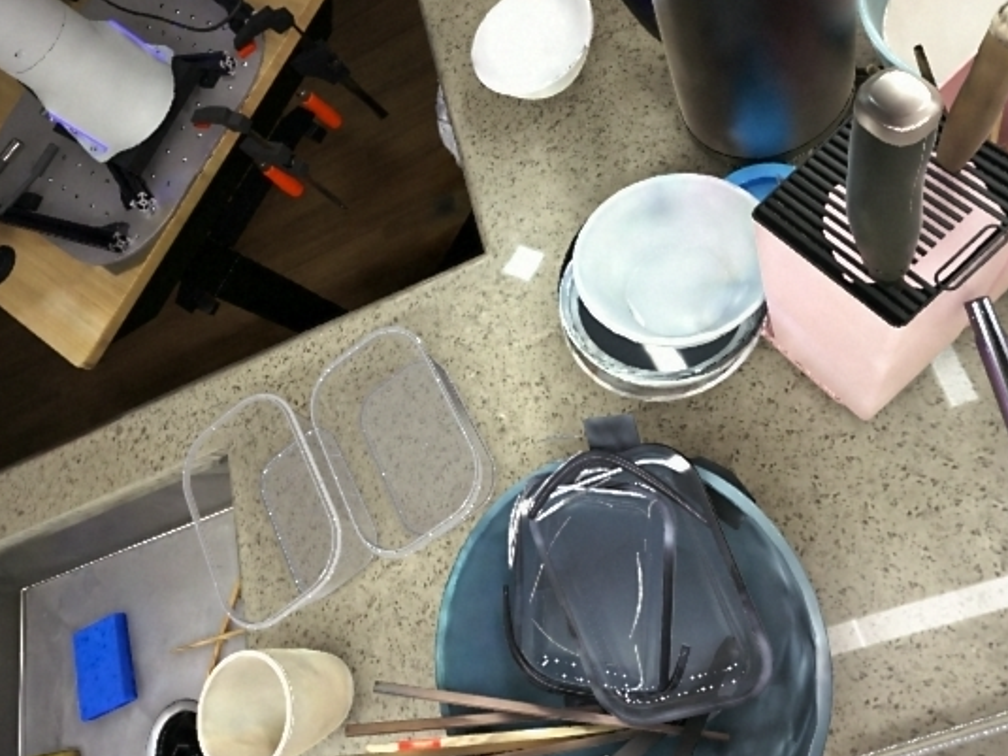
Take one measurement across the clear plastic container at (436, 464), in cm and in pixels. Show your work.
Real span: about 12.9 cm
Edges: (333, 473), (465, 404)
Apparent span = sqrt((465 - 333)^2 + (473 - 404)^2) = 149 px
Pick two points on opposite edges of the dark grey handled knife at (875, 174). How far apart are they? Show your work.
Real span: about 2.5 cm
Edges: (848, 170), (922, 183)
Apparent span = sqrt((922 - 848)^2 + (183 - 170)^2) = 75 px
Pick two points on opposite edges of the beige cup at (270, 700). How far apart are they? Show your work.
Real span: about 9.1 cm
Edges: (243, 650), (298, 753)
Apparent span = sqrt((298 - 243)^2 + (753 - 650)^2) = 117 px
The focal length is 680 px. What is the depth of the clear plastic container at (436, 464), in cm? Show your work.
Distance = focal length * real span / apparent span = 680 * 12.9 / 149 = 58.9 cm
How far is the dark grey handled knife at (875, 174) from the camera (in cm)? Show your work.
Distance = focal length * real span / apparent span = 680 * 2.5 / 75 = 22.7 cm
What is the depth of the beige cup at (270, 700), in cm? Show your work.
Distance = focal length * real span / apparent span = 680 * 9.1 / 117 = 52.9 cm
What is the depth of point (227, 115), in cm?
91.0
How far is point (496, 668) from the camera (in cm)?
50.1
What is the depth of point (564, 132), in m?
0.68
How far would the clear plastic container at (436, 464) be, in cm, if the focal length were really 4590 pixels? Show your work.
Distance = focal length * real span / apparent span = 4590 * 12.9 / 149 = 397.4 cm
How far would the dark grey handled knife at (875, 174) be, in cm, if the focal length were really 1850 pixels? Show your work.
Distance = focal length * real span / apparent span = 1850 * 2.5 / 75 = 61.7 cm
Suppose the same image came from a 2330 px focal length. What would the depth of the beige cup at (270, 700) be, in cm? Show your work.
Distance = focal length * real span / apparent span = 2330 * 9.1 / 117 = 181.2 cm
